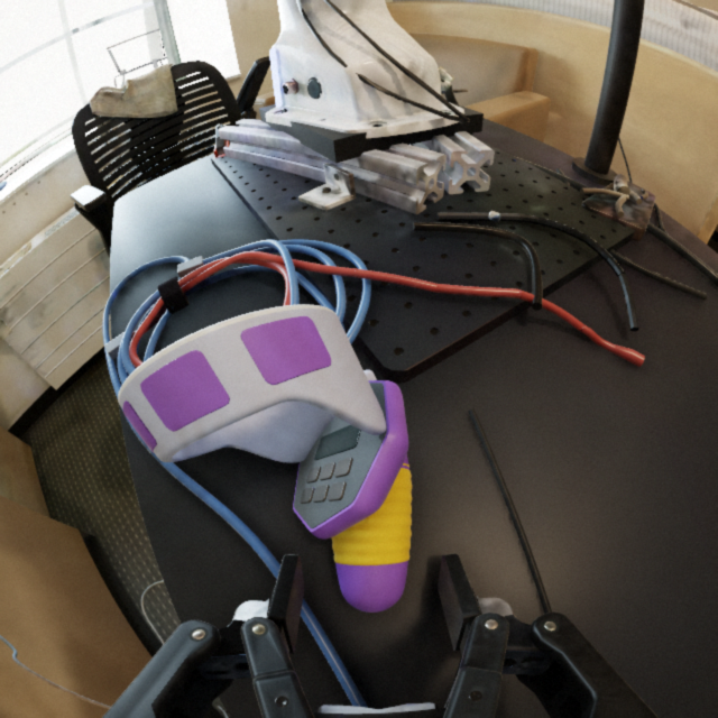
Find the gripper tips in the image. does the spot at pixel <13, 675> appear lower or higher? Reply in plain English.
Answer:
In the image, the spot at pixel <13, 675> appears lower than the gripper tips.
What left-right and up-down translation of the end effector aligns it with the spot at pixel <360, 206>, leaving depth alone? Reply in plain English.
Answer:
You point straight at the spot at pixel <360, 206> after moving 0.2 inches left and 7.7 inches up.
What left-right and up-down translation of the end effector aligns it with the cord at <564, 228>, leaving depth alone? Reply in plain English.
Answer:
You point straight at the cord at <564, 228> after moving 6.4 inches right and 7.0 inches up.
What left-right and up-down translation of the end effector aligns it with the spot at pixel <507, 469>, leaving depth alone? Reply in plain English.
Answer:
You point straight at the spot at pixel <507, 469> after moving 2.7 inches right and 1.1 inches up.
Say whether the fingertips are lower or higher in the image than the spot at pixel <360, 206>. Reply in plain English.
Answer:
The fingertips are lower in the image.
